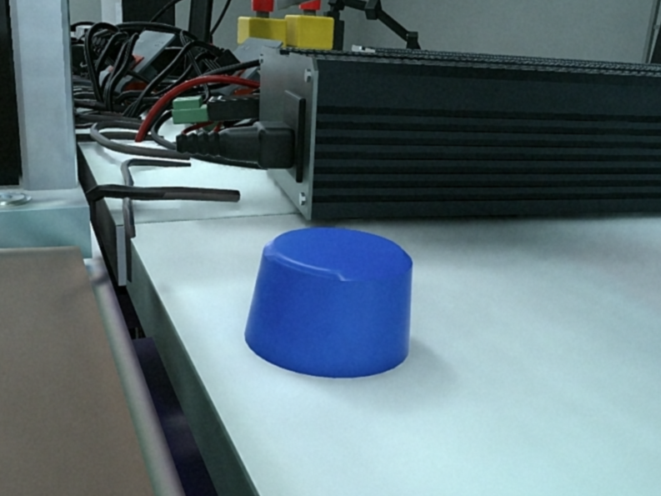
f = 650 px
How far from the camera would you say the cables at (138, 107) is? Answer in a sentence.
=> The cables at (138, 107) sit about 450 mm away.
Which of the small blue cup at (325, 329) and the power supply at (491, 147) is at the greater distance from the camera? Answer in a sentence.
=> The power supply is deeper.
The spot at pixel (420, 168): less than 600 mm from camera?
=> yes
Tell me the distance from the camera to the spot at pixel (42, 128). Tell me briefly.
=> 182 mm, roughly.
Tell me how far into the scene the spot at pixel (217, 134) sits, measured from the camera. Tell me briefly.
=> Estimated at 248 mm.
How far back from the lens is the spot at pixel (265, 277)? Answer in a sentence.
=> It's 148 mm away.
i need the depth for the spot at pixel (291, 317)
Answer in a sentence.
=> It's about 142 mm away.
